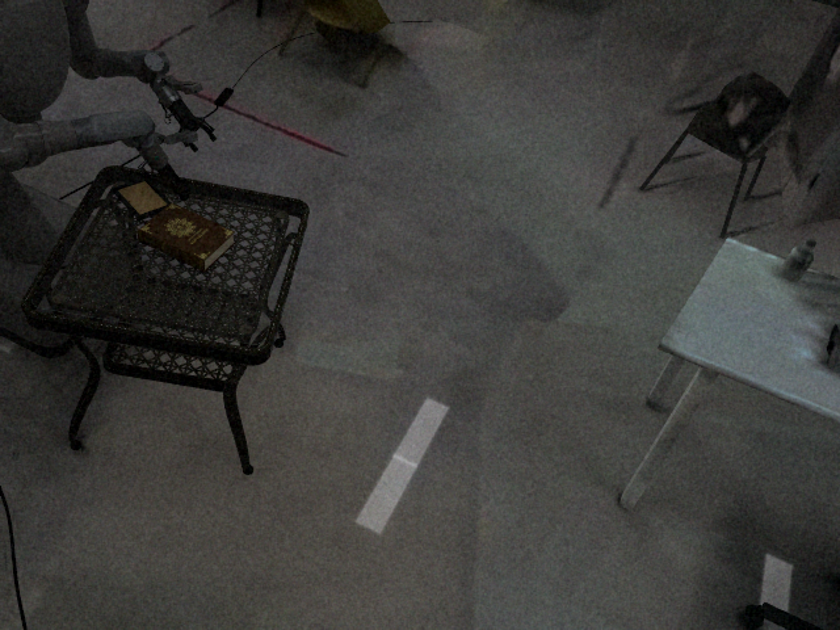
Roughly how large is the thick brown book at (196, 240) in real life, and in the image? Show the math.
Real size ≈ 22.4 cm
Endpoints: (151, 220), (224, 254)
Apparent size = sqrt((224 - 151)^2 + (254 - 220)^2) = 81 px
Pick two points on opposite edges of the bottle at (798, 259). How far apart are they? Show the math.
Real size ≈ 14.3 cm
Endpoints: (786, 279), (813, 238)
Apparent size = sqrt((813 - 786)^2 + (279 - 238)^2) = 49 px
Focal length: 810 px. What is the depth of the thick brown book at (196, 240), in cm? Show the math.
Depth = focal length * real size / apparent size = 810 * 22.4 / 81 = 224.0 cm
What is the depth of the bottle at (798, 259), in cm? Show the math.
Depth = focal length * real size / apparent size = 810 * 14.3 / 49 = 236.4 cm
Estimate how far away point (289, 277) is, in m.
2.284
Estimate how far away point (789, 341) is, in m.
2.272
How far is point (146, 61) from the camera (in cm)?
232.2
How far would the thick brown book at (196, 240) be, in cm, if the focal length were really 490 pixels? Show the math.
Depth = focal length * real size / apparent size = 490 * 22.4 / 81 = 135.5 cm
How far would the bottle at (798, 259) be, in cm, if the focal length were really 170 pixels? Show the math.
Depth = focal length * real size / apparent size = 170 * 14.3 / 49 = 49.6 cm
